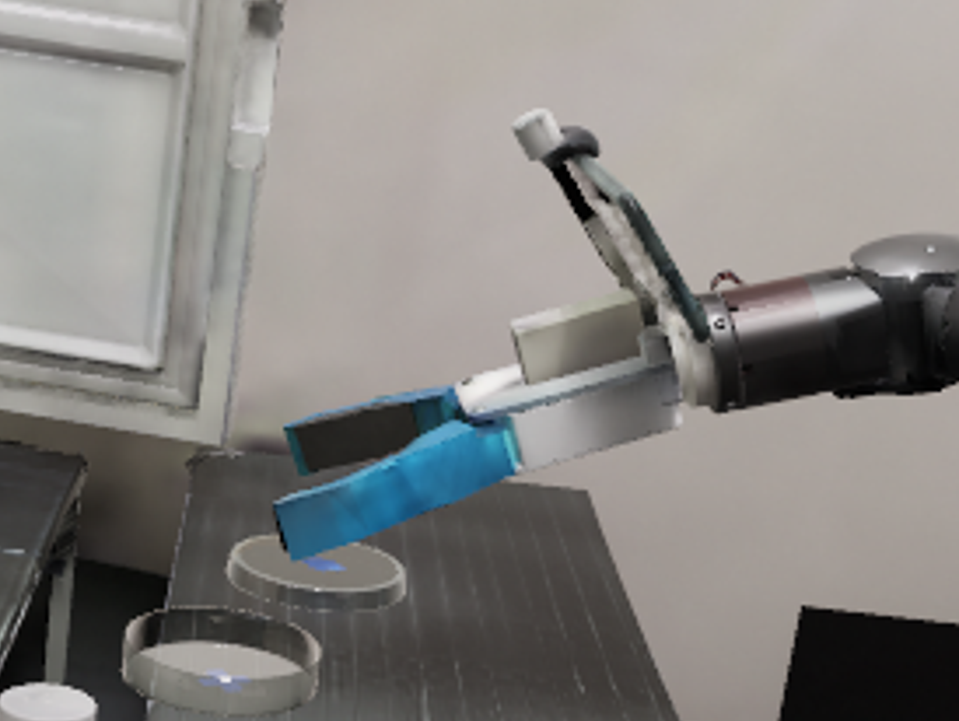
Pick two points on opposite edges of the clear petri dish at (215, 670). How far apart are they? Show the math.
True size ~ 8.8 cm
Edges: (123, 652), (318, 672)
Apparent size = sqrt((318 - 123)**2 + (672 - 652)**2) = 196 px
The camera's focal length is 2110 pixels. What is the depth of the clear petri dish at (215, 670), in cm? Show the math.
Distance from the camera = focal length * true size / apparent size = 2110 * 8.8 / 196 = 94.7 cm
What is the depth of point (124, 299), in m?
1.205
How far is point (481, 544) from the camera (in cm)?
123.0
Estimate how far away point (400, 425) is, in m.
1.020
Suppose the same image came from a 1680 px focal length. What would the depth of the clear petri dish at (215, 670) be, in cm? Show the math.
Distance from the camera = focal length * true size / apparent size = 1680 * 8.8 / 196 = 75.4 cm
